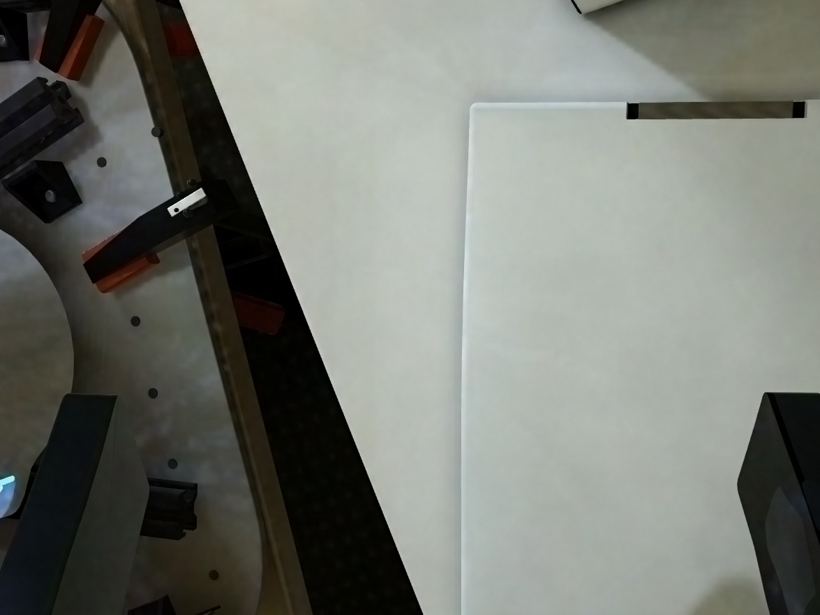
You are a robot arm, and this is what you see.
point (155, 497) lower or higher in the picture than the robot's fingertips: lower
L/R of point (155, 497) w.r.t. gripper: left
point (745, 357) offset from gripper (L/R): 78mm to the right
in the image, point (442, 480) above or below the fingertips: below
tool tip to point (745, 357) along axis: 75mm
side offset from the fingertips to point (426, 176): 4mm to the left
